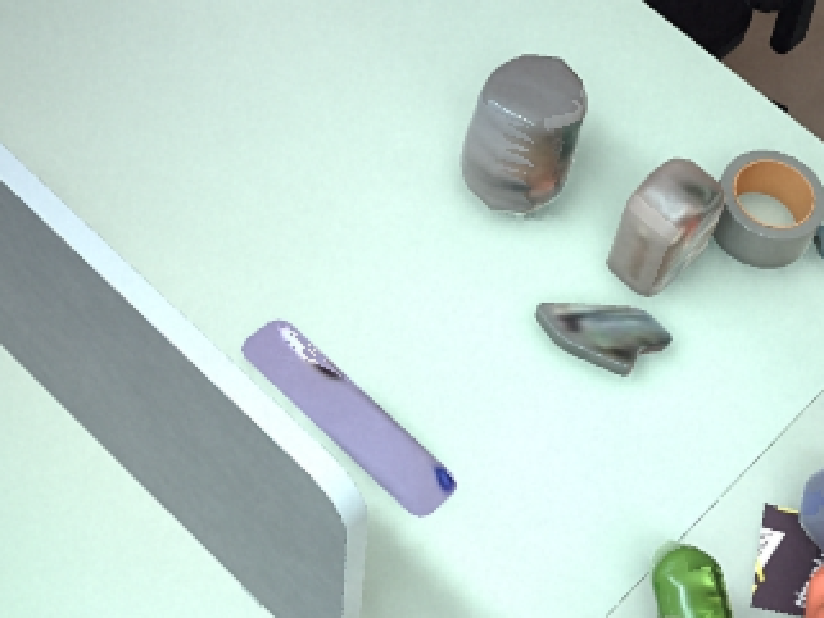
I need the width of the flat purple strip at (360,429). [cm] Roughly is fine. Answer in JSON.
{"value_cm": 5}
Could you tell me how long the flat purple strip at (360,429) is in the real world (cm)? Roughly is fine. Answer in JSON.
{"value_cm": 22}
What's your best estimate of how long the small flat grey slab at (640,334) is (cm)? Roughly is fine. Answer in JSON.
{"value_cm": 11}
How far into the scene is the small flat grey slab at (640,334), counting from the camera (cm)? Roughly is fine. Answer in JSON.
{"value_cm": 119}
